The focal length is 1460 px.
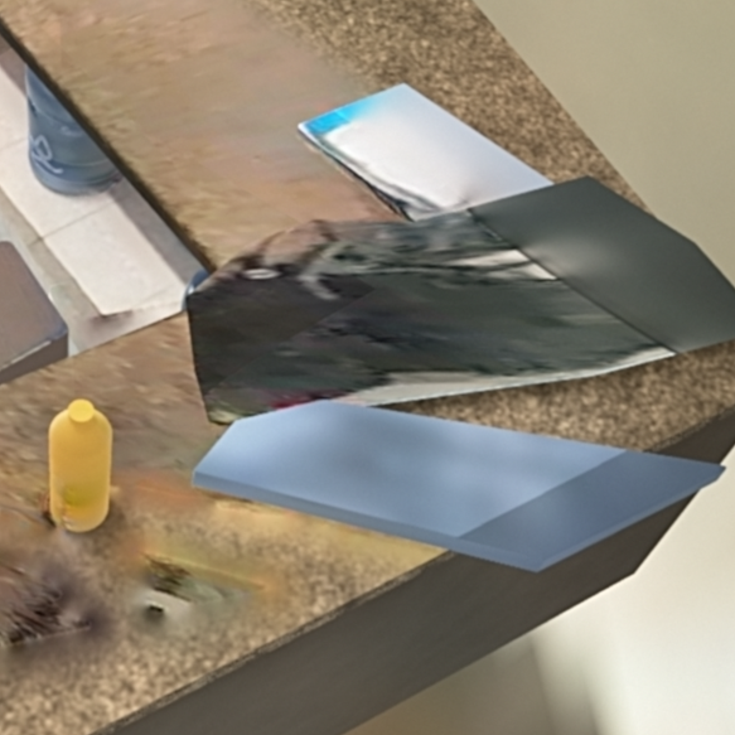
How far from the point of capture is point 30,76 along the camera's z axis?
348.5cm

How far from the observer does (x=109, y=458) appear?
222.5cm

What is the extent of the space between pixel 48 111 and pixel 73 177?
221 mm

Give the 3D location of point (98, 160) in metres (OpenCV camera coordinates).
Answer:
(-0.676, -0.519, 3.646)

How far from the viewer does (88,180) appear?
3695mm

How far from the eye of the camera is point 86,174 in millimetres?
3672

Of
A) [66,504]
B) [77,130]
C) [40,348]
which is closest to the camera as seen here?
[66,504]

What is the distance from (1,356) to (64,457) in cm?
81.4

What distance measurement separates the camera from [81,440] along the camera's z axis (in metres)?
2.15

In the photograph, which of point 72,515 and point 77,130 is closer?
point 72,515

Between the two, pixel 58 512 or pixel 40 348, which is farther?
pixel 40 348

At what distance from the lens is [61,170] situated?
3.65 metres

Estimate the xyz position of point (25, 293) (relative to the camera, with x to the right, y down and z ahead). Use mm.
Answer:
(-711, -155, 3001)

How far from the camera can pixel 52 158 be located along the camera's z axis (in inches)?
143.33

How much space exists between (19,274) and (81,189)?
742mm

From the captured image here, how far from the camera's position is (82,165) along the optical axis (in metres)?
3.65

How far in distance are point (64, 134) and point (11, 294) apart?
0.69 meters

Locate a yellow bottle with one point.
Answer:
(87, 441)
